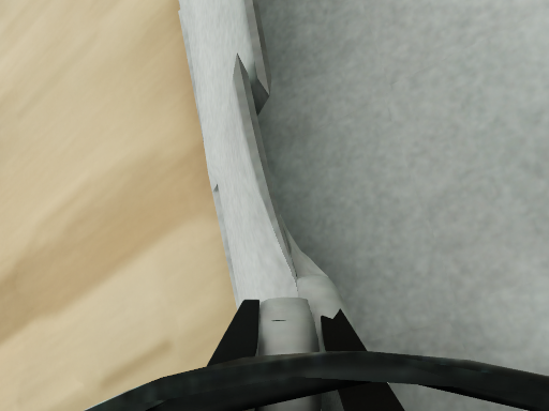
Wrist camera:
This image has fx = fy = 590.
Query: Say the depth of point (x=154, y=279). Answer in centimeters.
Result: about 24.7 centimeters
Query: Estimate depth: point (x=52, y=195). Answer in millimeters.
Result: about 295 millimeters
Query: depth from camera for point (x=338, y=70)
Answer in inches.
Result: about 7.8 inches
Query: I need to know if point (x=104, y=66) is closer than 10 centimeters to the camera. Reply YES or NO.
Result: NO
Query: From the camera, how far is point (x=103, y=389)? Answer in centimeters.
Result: about 25.8 centimeters
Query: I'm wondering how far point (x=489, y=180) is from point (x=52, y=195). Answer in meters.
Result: about 0.214 meters
